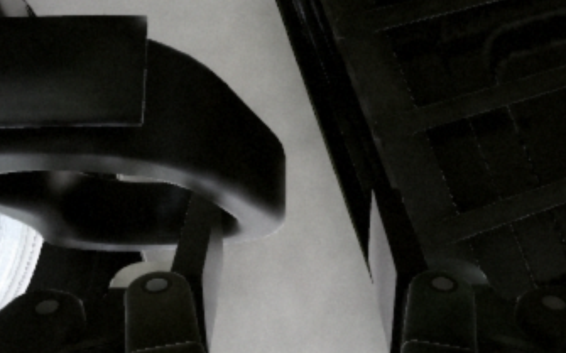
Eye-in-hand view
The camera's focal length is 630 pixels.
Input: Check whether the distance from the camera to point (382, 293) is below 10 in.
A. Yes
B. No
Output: A
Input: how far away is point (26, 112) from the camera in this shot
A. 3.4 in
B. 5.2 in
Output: A
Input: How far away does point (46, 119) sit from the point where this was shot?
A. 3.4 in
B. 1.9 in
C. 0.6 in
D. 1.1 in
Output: A
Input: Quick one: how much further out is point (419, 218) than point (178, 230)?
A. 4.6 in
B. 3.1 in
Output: B
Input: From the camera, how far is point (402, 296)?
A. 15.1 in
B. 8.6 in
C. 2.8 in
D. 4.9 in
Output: D
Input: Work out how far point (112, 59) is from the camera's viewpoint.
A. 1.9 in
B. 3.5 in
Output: B
